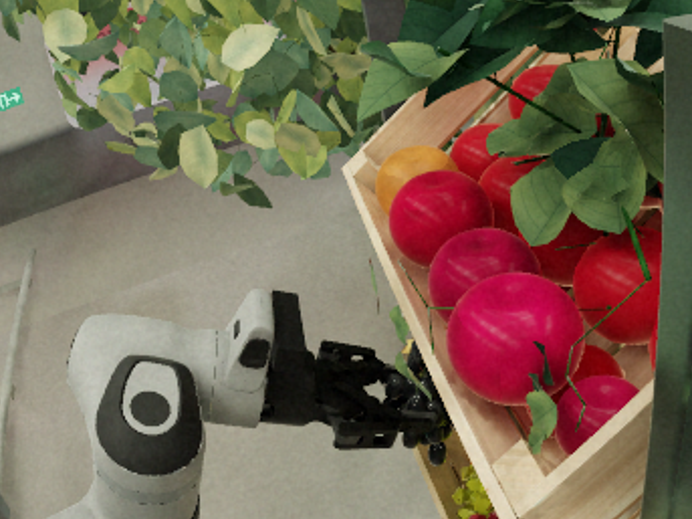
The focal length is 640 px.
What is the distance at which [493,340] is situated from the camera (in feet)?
1.054

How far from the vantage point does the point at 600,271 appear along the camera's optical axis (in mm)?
367

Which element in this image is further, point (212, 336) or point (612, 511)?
point (212, 336)

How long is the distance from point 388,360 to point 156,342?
1745 millimetres

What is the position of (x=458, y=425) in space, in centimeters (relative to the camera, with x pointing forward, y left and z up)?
(31.9, -5.6, -8.6)

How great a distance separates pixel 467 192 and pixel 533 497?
0.846ft

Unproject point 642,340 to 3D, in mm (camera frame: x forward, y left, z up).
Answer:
(367, -183, -55)

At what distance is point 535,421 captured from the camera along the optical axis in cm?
29.4

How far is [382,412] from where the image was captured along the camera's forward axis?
0.590 m

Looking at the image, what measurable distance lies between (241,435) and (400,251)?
68.41 inches

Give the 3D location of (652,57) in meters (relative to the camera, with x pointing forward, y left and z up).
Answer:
(0.337, -0.183, 0.121)

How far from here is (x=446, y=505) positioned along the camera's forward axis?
67.4 centimetres

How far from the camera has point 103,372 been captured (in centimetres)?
51.0

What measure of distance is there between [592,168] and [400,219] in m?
0.151

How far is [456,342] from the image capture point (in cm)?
33.9

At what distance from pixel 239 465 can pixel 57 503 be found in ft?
2.210

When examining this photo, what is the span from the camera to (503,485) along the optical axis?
0.908 feet

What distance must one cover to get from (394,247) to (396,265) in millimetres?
44

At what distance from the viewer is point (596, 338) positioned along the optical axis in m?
0.441
